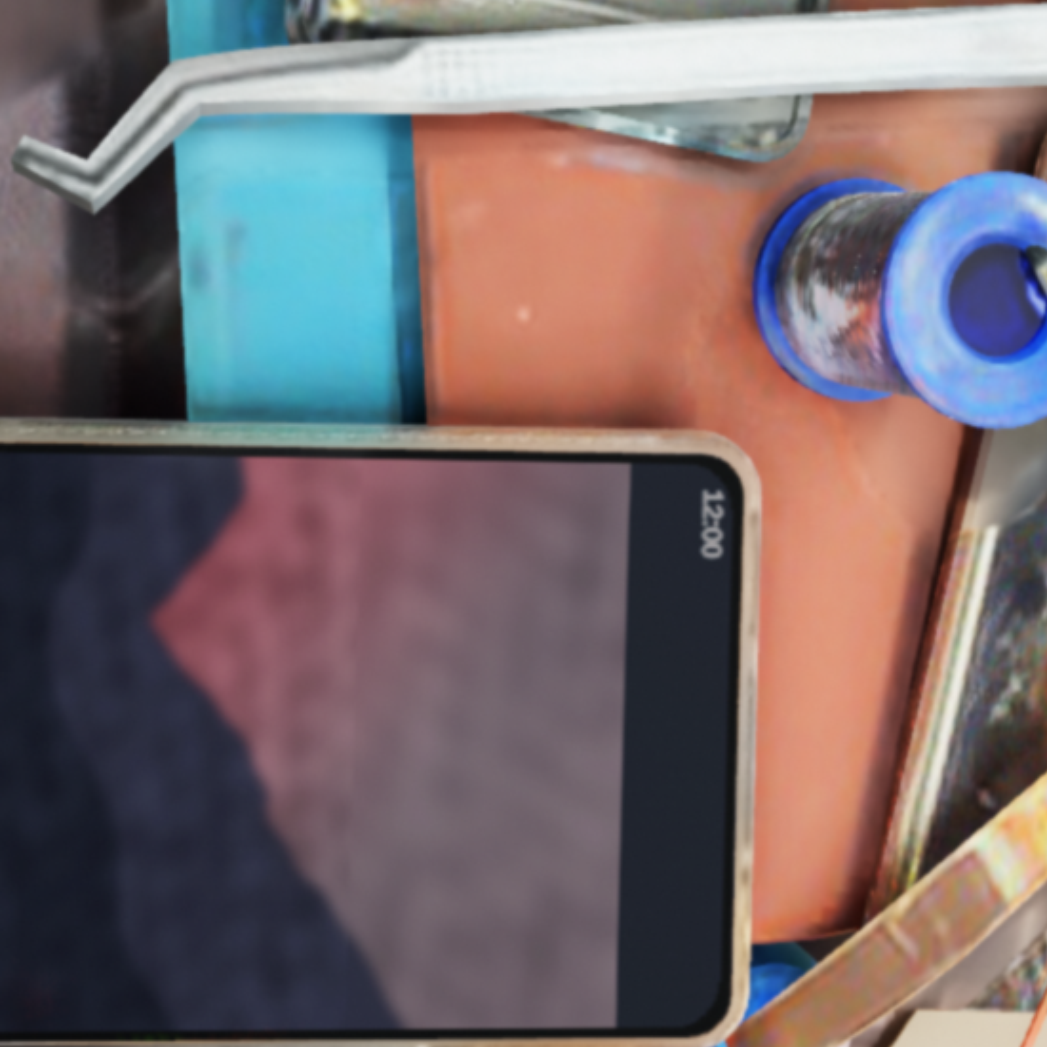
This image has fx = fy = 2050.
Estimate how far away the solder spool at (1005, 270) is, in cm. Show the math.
Real size ≈ 3.1 cm
Endpoints: (970, 424), (1028, 175)
Size in the image = √((1028 - 970)² + (424 - 175)²) = 256 px
Distance = focal length × real size / size in the image = 2050 × 3.1 / 256 = 24.8 cm
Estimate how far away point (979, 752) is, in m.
0.291
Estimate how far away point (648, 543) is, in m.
0.263
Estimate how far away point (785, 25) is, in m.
0.270
